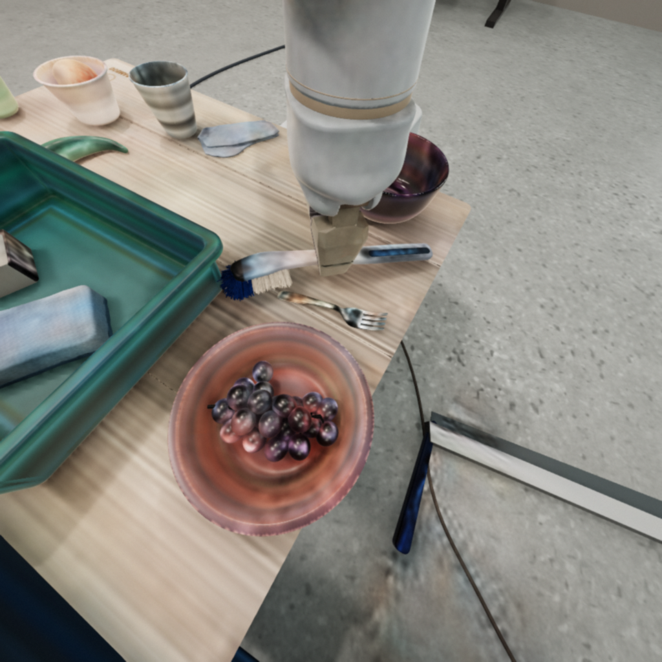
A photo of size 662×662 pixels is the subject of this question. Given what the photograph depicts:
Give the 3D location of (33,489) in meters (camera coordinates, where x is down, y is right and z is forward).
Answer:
(0.132, -0.247, 0.210)

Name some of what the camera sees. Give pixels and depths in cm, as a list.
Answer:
- long green vegetable (95, 144): 38.4 cm
- striped container (170, 88): 35.7 cm
- grey cloth (255, 131): 42.7 cm
- dark grapes (256, 410): 20.6 cm

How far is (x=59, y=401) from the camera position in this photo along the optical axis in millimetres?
174

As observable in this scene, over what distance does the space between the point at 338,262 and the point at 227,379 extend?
157 millimetres

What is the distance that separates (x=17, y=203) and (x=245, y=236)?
290 mm

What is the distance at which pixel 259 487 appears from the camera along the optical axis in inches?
8.22

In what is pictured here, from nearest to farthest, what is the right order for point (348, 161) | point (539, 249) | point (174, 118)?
point (348, 161), point (174, 118), point (539, 249)

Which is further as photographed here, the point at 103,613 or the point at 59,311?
the point at 59,311

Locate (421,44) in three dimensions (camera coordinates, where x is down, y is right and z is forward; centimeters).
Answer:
(-14.4, 4.5, 12.8)

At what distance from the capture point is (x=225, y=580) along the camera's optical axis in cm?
19.3

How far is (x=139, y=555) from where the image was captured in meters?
0.196

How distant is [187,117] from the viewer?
1.309ft

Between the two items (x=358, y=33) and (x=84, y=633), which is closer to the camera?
(x=358, y=33)

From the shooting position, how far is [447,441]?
630 millimetres

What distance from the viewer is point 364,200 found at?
0.177m

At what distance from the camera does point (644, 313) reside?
34.80 inches

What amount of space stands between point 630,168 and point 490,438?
164.4 centimetres

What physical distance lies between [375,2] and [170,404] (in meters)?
0.304
